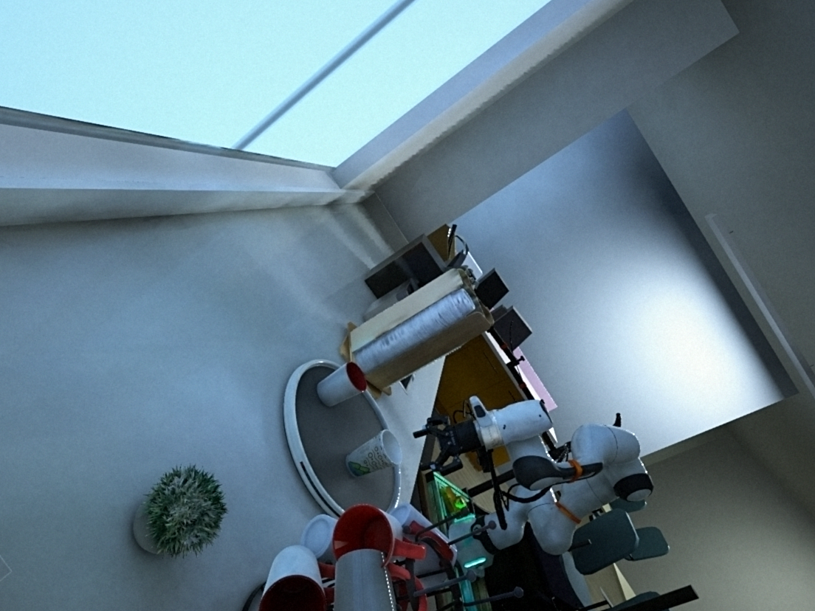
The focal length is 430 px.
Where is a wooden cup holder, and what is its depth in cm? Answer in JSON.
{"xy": [380, 378], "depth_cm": 144.5}
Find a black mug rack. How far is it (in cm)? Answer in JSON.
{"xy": [470, 573], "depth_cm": 53.2}
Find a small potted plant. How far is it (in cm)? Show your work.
Location: (187, 516)
Edges: (145, 498), (220, 528)
Size in pixels = sqrt((220 - 145)^2 + (528 - 498)^2) = 81 px
Actual size ≈ 11.7 cm
Distance from the camera = focal length * actual size / size in pixels = 430 * 11.7 / 81 = 62.1 cm
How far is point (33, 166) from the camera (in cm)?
68.7
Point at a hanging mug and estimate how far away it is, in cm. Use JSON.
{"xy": [352, 609], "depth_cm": 53.6}
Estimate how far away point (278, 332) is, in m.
1.202
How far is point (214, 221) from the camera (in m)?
1.231
